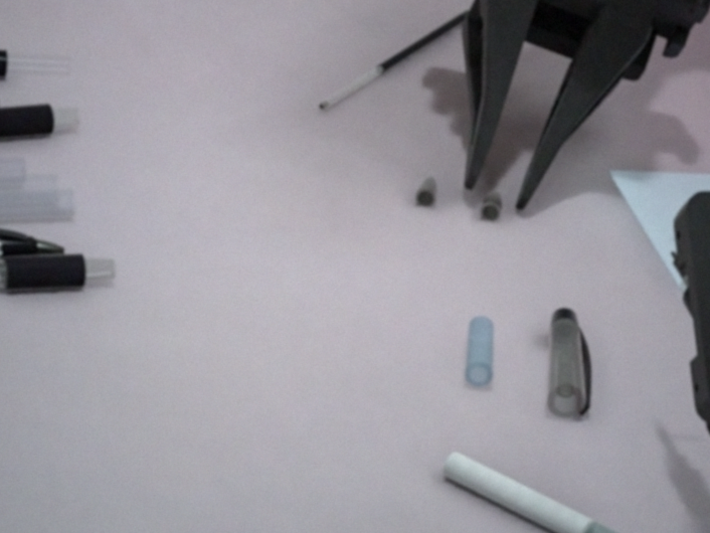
the pen barrel located at x=510, y=493 → the point at x=659, y=132 length ... 30 centimetres.
the point at x=292, y=426 → the point at x=675, y=63 length ... 36 centimetres.
the point at x=606, y=510 → the point at x=89, y=189 length ... 26 centimetres.
the point at x=500, y=457 → the point at x=29, y=171 length ... 24 centimetres.
depth reading for the pen barrel located at x=510, y=493 ... 114 centimetres.
